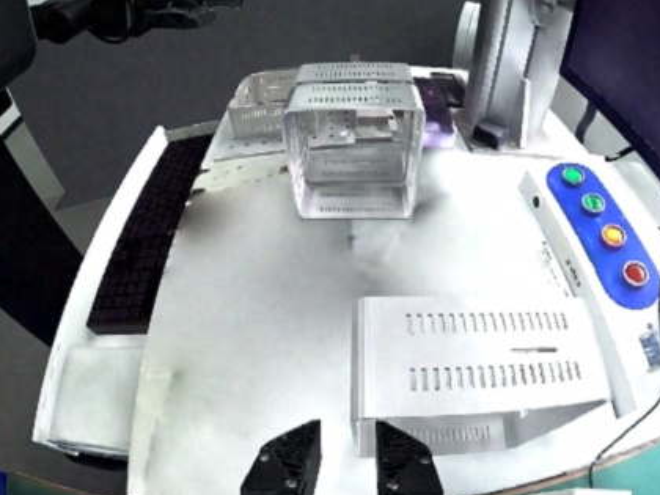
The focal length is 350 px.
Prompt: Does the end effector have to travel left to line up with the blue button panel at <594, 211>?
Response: no

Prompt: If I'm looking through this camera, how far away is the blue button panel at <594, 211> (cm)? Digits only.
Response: 32.1

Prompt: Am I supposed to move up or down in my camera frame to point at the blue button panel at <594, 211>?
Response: up

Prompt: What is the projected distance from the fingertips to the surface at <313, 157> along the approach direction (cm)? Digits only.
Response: 27.8

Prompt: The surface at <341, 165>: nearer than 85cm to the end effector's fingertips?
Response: yes

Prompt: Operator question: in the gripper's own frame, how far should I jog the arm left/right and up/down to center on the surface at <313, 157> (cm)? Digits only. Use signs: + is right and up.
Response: -6.6, 24.8

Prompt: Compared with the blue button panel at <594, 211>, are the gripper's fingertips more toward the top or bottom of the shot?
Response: bottom

